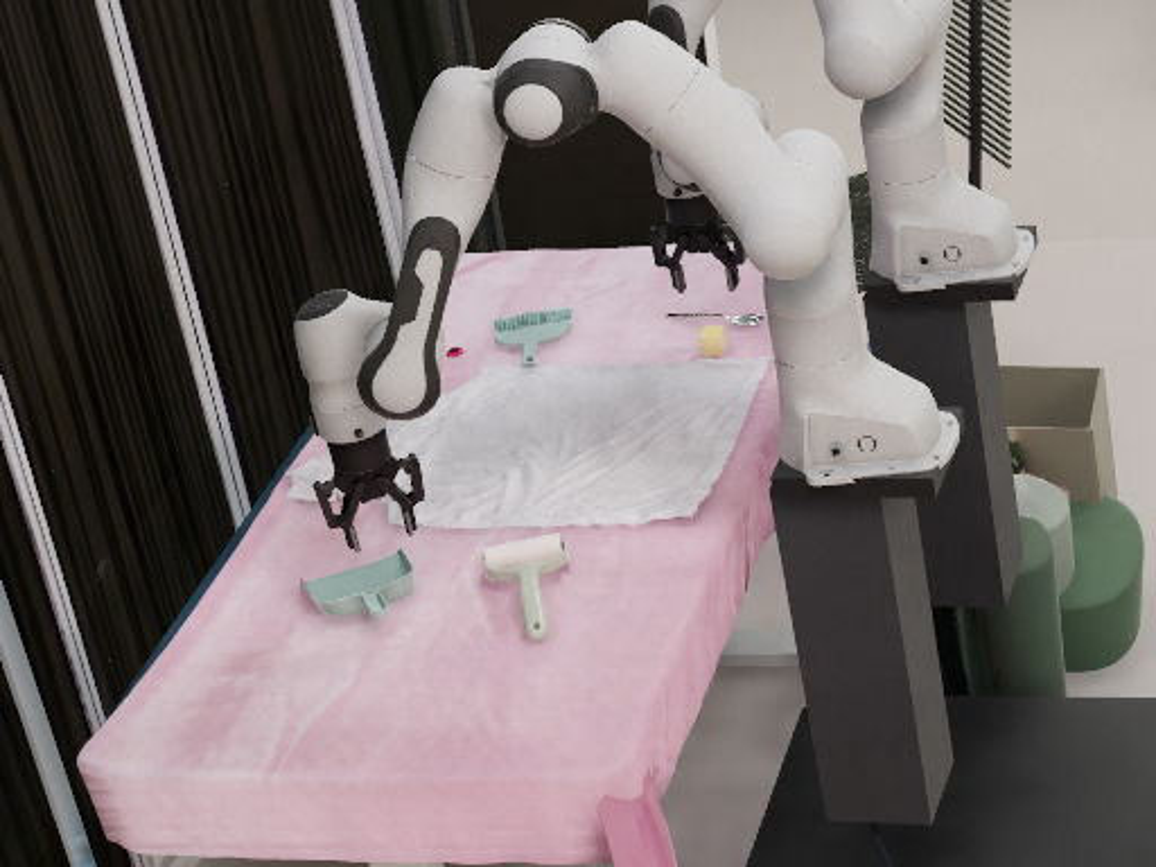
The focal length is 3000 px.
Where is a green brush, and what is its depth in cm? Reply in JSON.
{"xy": [527, 337], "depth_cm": 447.4}
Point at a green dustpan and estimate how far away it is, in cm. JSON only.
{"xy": [339, 588], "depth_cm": 395.5}
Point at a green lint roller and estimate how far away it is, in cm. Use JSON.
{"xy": [518, 561], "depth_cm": 387.7}
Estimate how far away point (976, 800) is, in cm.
423.6
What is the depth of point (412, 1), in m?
5.039
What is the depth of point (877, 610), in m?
3.709
